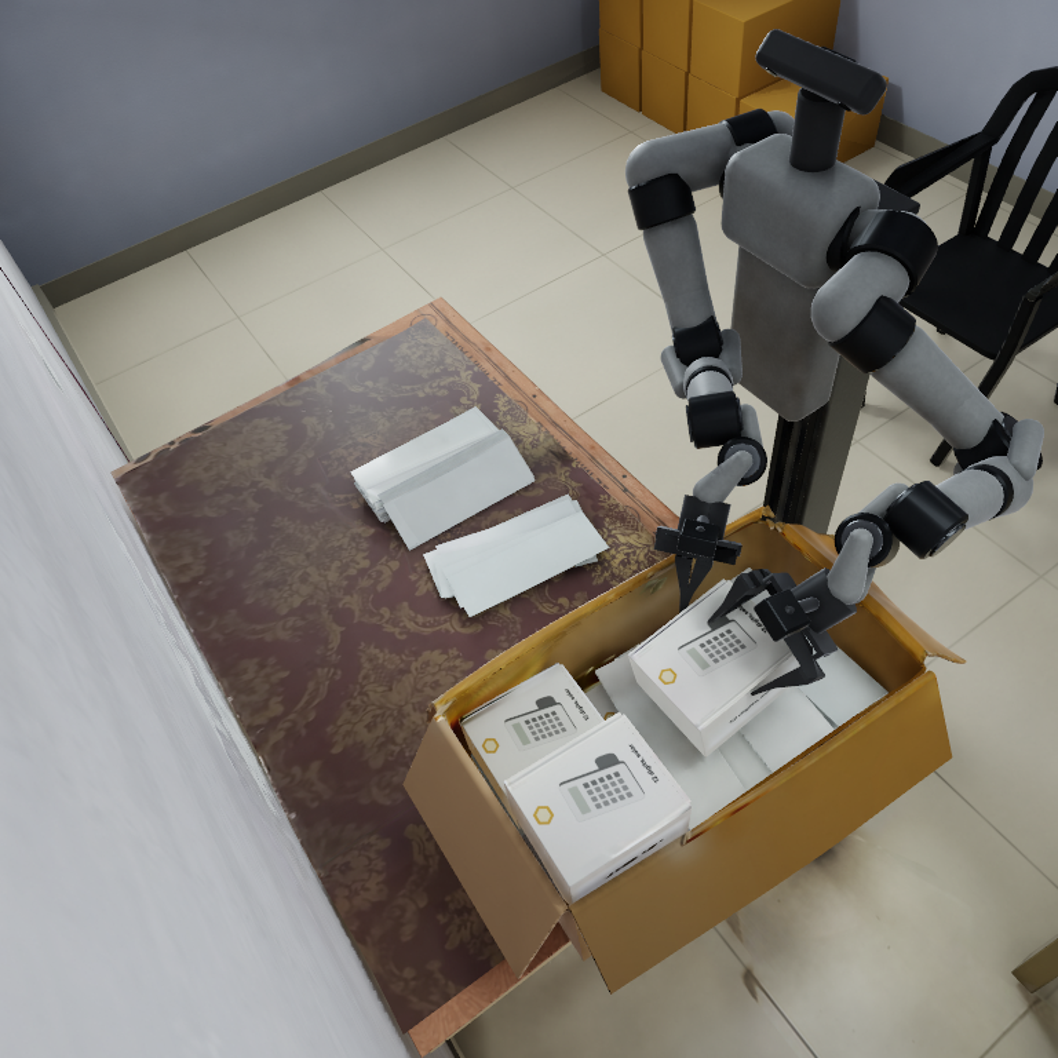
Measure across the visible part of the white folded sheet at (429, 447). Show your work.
Physical span ≈ 26.4 cm
Edges: (363, 492), (482, 412)
Span in pixels = √((482 − 363)² + (492 − 412)²) = 143 px
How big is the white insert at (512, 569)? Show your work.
Physical span ≈ 25.1 cm
Edges: (458, 597), (595, 529)
Span in pixels = √((595 − 458)² + (597 − 529)²) = 153 px
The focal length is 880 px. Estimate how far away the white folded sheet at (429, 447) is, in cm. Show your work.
Depth = focal length × physical span / span in pixels = 880 × 26.4 / 143 = 162.5 cm
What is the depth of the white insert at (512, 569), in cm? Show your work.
Depth = focal length × physical span / span in pixels = 880 × 25.1 / 153 = 144.4 cm
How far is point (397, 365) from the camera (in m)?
1.783
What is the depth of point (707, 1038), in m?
1.729
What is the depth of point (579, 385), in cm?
288.9
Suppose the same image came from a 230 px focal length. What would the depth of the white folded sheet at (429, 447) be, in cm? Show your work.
Depth = focal length × physical span / span in pixels = 230 × 26.4 / 143 = 42.5 cm
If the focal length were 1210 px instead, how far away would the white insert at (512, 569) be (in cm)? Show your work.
Depth = focal length × physical span / span in pixels = 1210 × 25.1 / 153 = 198.5 cm
